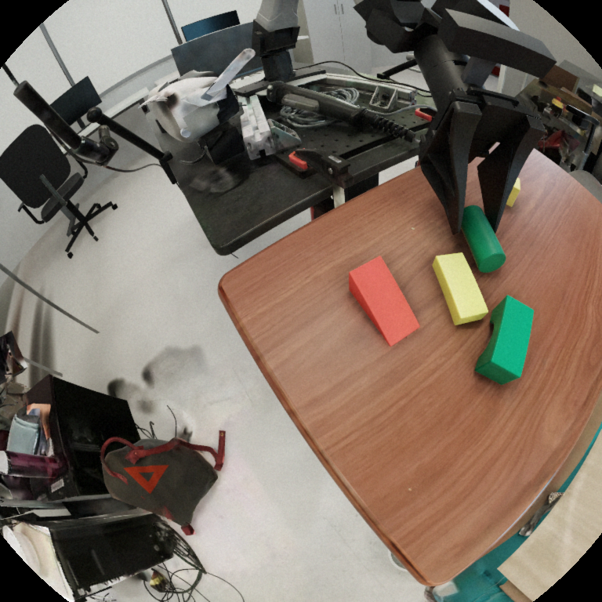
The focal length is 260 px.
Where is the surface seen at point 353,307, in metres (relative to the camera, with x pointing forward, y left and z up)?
(0.210, -0.042, -0.005)

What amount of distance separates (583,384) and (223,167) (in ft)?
1.755

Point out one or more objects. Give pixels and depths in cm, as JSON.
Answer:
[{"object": "grey bag", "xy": [183, 468], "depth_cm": 66.3}, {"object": "green cylinder", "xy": [487, 248], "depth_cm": 18.3}, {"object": "green arch block", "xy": [512, 332], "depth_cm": 14.7}, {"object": "dark purple bottle", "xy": [52, 462], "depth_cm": 41.6}, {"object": "red wedge block", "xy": [398, 320], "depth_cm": 19.1}, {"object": "black computer", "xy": [130, 542], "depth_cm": 48.5}]

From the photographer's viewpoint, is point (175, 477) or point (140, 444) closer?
point (175, 477)

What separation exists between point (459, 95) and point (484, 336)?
19.1cm

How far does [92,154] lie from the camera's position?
215 millimetres

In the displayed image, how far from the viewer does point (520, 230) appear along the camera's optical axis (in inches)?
8.60

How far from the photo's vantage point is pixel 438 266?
0.201m

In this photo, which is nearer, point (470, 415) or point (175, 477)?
point (470, 415)

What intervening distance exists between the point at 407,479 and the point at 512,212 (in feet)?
1.003

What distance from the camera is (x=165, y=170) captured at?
0.436 meters

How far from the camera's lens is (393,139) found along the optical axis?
0.337 meters

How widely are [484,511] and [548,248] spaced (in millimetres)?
277

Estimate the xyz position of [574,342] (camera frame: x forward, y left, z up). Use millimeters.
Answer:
(151, -263, -40)

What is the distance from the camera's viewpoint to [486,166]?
0.623ft

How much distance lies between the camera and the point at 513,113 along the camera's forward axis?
115 millimetres

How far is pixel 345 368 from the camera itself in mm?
188
